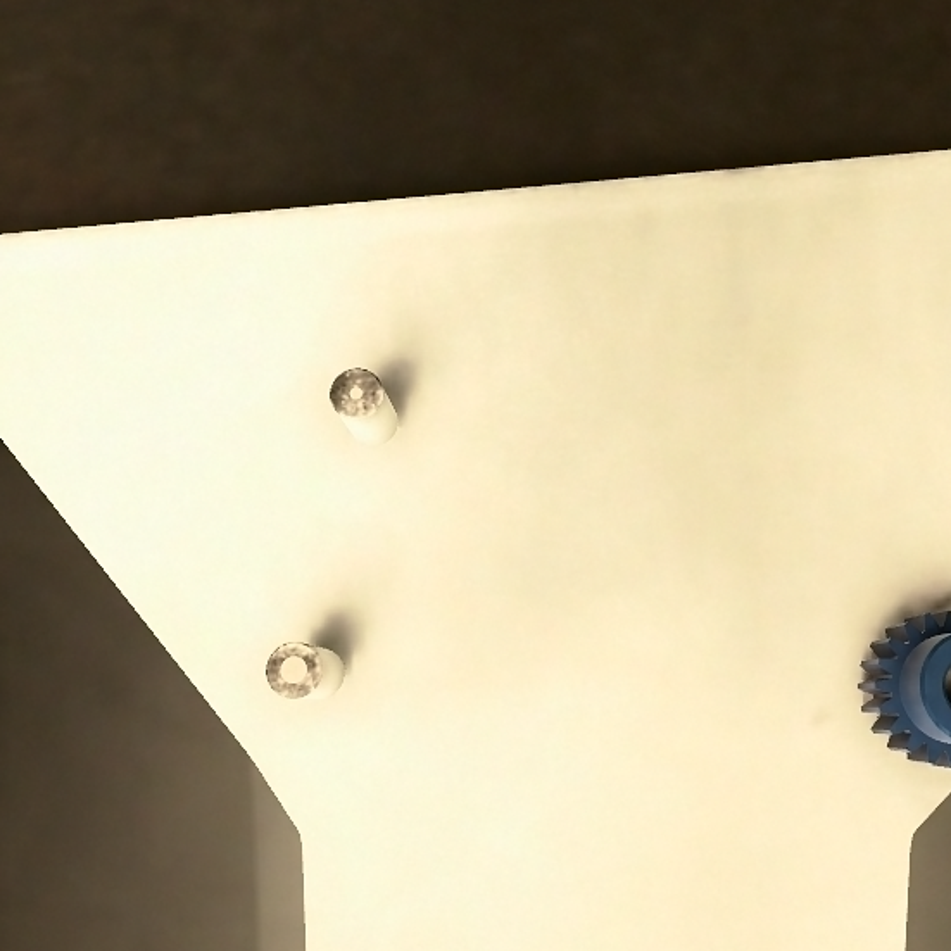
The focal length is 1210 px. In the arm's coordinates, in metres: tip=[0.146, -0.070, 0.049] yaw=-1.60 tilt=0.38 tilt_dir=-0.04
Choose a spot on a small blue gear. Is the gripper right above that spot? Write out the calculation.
Small blue gear: pixel (905, 672)
Going straight down, the gripper lands at: (578, 806)
Gap right in the image: about 0.045 m
Gap up in the image: about 0.019 m
Image right, in the arm's axes = (cos(yaw), sin(yaw)) = (cos(-1.60), sin(-1.60)) = (-0.029, -1.000)
Image up, in the arm's axes = (-sin(yaw), cos(yaw)) = (1.000, -0.029)
Move = gap right * image right + gap up * image up = 0.045 * (-0.029, -1.000) + 0.019 * (1.000, -0.029) = (0.018, -0.046) m
Goal = tip + move = (0.146, -0.070) + (0.018, -0.046) = (0.164, -0.116) m
Distance to move = sqrt(0.018^2 + (-0.046)^2) = 0.049 m
Lined up (within 0.02 m)? 0.049 >= 0.02, so no
